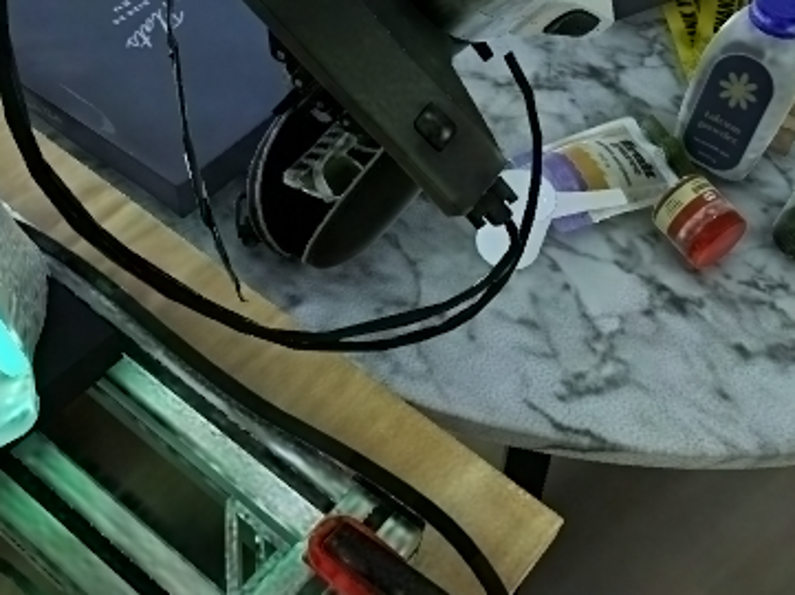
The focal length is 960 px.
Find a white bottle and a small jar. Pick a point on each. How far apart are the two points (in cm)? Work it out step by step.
White bottle: pixel (749, 62), depth ~ 62.8 cm
Small jar: pixel (697, 208), depth ~ 62.9 cm
Gap in the image plane ~ 10.1 cm
Depth gap = 62.9 - 62.8 = 0.1 cm
Straight-line distance = sqrt(gap in the image plane**2 + depth gap**2) = sqrt(10.1**2 + 0.1**2) = 10.1 cm
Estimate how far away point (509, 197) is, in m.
0.465
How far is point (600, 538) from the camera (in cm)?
135.3
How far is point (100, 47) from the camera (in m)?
0.682
